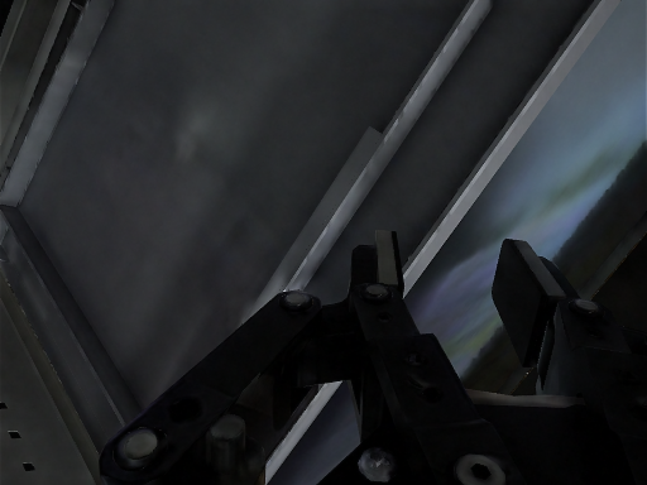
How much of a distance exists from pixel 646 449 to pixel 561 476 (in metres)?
0.012

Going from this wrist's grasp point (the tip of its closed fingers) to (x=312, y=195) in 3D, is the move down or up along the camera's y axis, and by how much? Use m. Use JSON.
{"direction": "up", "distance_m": 0.029}

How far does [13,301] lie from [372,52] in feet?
2.159

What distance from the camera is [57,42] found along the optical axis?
0.791m

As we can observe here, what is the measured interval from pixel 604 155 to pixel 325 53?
217 mm

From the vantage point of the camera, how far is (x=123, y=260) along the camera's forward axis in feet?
1.051

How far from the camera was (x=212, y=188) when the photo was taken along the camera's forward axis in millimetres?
283

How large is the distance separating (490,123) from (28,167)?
35.3 cm

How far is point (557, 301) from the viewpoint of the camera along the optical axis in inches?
4.89

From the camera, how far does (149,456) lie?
0.073 meters

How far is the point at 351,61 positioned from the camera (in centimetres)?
24.1

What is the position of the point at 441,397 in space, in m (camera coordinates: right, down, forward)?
(0.019, 0.025, 0.080)

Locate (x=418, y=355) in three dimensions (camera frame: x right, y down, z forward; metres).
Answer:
(0.017, 0.020, 0.090)

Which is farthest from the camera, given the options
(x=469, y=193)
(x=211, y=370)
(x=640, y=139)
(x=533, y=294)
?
(x=640, y=139)

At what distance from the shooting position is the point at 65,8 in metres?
0.793

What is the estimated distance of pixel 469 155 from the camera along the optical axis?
7.80 inches

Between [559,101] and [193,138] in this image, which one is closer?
[559,101]

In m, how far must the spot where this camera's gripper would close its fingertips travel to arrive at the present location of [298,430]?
0.105

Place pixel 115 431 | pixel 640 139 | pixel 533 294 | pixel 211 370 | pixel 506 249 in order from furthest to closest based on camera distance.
pixel 640 139 → pixel 115 431 → pixel 506 249 → pixel 533 294 → pixel 211 370

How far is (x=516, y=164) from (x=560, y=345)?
15.4 centimetres

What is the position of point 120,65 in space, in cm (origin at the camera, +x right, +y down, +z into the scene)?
(-13.9, -12.2, 34.9)

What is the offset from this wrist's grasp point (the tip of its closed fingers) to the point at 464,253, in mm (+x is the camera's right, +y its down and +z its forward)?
(37, 0, 108)

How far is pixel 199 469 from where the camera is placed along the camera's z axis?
0.261 feet

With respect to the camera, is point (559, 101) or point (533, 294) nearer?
point (533, 294)

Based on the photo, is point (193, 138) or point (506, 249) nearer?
point (506, 249)

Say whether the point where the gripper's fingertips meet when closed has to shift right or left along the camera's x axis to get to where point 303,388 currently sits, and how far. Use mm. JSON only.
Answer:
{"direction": "left", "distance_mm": 43}

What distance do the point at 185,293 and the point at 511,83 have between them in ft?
0.645
